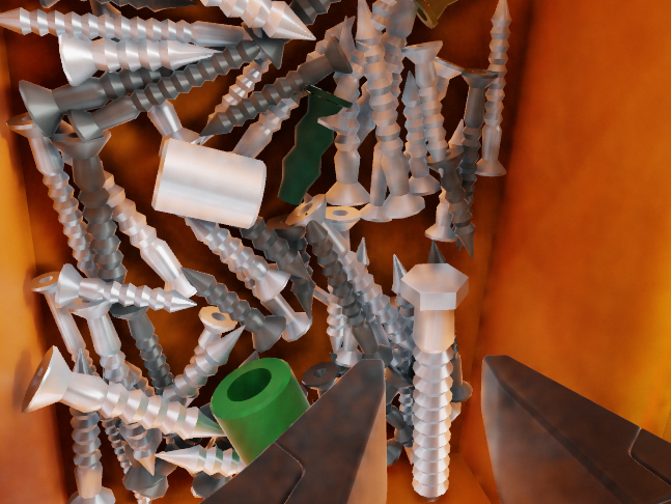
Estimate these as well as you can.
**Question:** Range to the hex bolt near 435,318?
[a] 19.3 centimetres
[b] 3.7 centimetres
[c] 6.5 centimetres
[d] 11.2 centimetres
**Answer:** d

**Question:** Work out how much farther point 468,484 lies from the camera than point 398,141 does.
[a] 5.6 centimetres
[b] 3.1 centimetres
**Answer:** b

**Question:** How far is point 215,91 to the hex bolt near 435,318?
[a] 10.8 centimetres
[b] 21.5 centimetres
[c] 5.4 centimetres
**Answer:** c

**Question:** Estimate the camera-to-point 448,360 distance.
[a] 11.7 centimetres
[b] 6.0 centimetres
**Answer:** a

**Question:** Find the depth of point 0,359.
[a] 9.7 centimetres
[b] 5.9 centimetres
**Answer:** a

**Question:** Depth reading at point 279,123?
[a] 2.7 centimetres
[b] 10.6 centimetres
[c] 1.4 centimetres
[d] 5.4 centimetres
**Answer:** b

